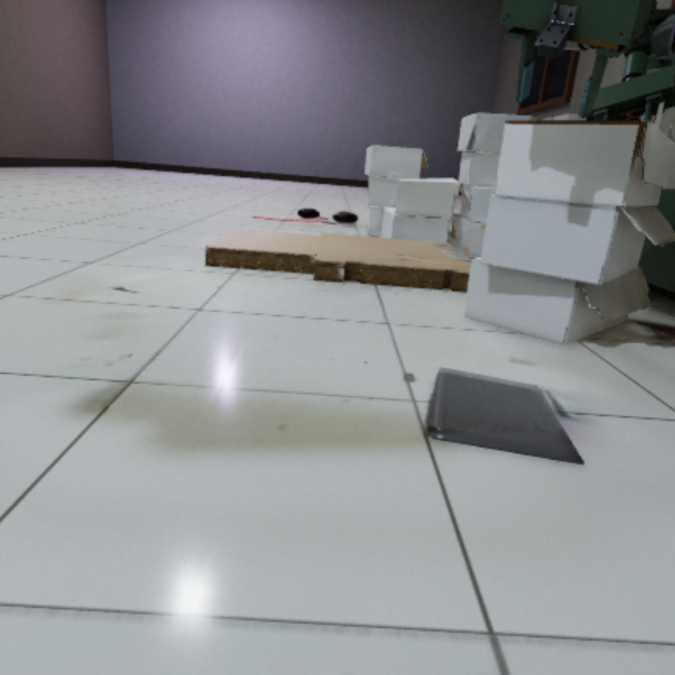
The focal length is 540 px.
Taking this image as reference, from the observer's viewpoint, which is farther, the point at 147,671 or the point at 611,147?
the point at 611,147

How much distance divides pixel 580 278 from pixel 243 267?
2.357ft

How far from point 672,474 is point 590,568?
0.608 feet

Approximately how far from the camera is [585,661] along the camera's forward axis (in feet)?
0.91

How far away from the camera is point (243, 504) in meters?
0.38

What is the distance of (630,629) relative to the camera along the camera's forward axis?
302 millimetres

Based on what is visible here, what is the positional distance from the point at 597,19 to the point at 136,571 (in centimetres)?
68.4

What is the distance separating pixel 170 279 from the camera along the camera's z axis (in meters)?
1.06

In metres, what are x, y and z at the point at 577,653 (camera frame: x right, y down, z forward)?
(0.128, 0.169, 0.282)

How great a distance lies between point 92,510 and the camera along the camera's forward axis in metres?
0.36

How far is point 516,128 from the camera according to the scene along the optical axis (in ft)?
2.57

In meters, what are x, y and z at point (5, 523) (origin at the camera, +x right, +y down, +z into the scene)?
(-0.216, 0.121, 0.345)

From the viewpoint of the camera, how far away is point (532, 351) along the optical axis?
0.79 m

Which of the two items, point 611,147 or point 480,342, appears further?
point 480,342

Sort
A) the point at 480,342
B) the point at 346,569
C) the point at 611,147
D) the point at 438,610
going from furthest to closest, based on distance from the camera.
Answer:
the point at 480,342
the point at 611,147
the point at 346,569
the point at 438,610

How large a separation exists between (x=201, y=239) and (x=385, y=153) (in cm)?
78.1

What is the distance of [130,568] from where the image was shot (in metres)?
0.32

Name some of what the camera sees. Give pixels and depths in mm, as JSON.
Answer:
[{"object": "dark flat panel", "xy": [462, 417], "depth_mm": 546}]
